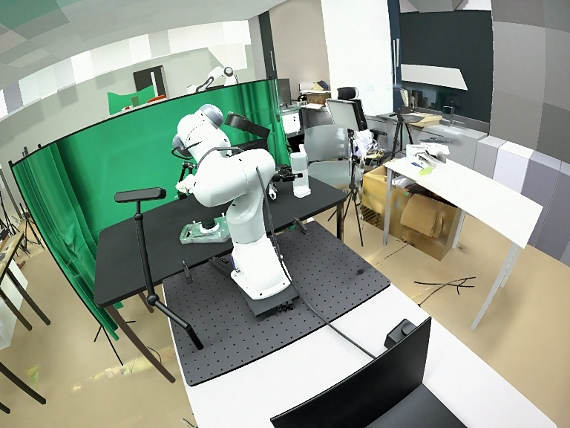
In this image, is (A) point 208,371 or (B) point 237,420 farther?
(A) point 208,371

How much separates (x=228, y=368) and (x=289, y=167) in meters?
1.044

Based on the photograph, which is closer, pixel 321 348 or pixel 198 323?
pixel 321 348

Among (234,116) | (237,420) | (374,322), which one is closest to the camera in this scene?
(237,420)

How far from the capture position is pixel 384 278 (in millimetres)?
820

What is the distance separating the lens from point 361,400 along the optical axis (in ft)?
1.281

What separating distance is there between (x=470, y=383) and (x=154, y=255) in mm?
1240

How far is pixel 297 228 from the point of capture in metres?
1.126

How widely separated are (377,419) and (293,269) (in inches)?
22.37

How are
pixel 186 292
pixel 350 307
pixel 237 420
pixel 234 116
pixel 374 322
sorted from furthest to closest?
pixel 234 116 → pixel 186 292 → pixel 350 307 → pixel 374 322 → pixel 237 420

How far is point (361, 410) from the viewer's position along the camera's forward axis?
40.3 cm

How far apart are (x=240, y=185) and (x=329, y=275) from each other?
426mm

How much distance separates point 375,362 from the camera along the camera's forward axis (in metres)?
0.376

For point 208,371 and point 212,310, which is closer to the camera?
point 208,371

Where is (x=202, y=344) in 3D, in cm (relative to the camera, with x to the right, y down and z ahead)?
(-23.2, 36.6, 66.5)

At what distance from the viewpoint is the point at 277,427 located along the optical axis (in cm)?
31.9

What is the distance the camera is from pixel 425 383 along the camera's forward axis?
1.646 ft

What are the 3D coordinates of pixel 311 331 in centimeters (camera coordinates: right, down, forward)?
(7.3, 32.5, 69.1)

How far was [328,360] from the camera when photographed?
615 millimetres

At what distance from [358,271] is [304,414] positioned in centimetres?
58.5

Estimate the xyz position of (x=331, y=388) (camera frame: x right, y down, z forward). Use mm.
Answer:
(72, 269, 349)

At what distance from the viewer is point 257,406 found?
0.524 meters

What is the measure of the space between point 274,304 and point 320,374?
0.821 feet
